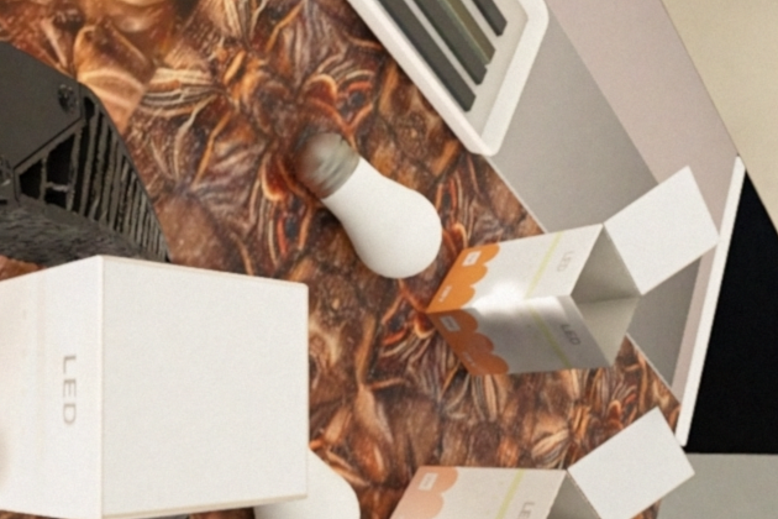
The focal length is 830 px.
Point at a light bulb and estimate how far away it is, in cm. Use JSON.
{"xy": [330, 172], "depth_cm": 35.0}
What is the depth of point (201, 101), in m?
0.33
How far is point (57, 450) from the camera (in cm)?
16.0
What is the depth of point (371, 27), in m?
0.40
